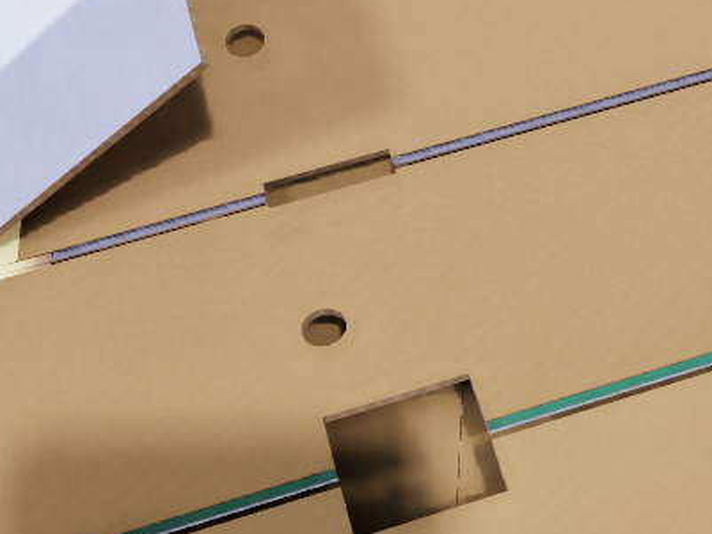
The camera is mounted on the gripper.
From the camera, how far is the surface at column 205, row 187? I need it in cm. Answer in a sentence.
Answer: In this image, the depth of the surface at column 205, row 187 is roughly 32.0 centimetres.
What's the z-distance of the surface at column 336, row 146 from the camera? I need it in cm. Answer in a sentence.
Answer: Along the camera's viewing axis, the surface at column 336, row 146 is 32.1 centimetres out.
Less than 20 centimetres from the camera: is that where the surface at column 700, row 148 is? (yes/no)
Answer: no
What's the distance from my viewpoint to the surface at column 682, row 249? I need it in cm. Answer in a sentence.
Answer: The distance between the lens and the surface at column 682, row 249 is 28.4 centimetres.
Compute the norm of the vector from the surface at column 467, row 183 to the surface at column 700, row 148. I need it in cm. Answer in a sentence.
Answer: As the crow flies, the surface at column 467, row 183 to the surface at column 700, row 148 is 6.6 centimetres.
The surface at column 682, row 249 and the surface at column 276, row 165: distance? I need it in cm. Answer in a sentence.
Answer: The surface at column 276, row 165 lies at a distance from the surface at column 682, row 249 of about 11.6 centimetres.
